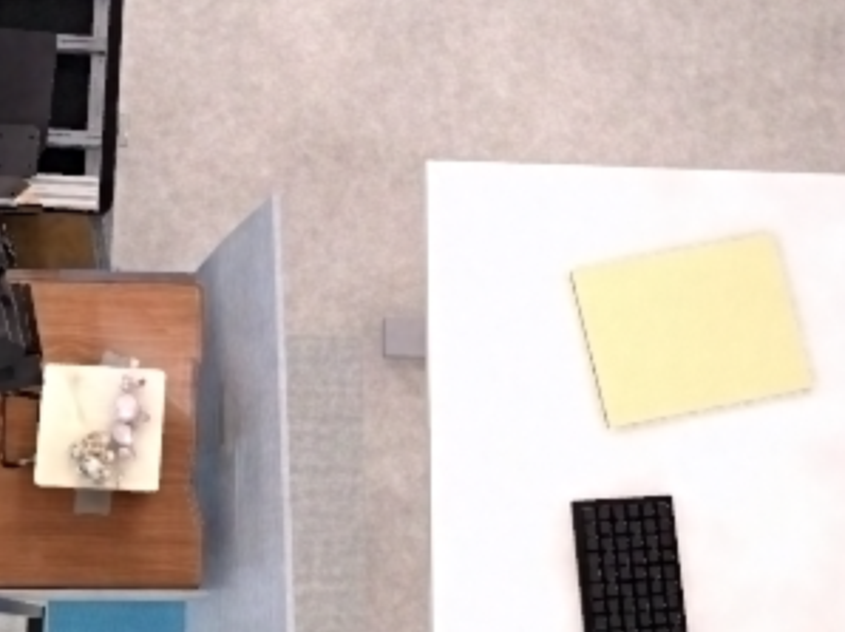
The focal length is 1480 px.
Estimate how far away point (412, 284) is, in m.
2.65
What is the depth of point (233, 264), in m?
1.89
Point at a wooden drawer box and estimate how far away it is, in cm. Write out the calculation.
Pixel: (89, 389)
Edge pixels: (93, 512), (107, 351)
Span in pixels = √((107 - 93)² + (512 - 351)²) = 162 px
True span ≈ 20.7 cm
Distance from the camera = focal length × true span / span in pixels = 1480 × 20.7 / 162 = 189.1 cm
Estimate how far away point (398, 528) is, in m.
2.57
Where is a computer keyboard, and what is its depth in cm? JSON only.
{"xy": [628, 607], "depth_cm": 183.0}
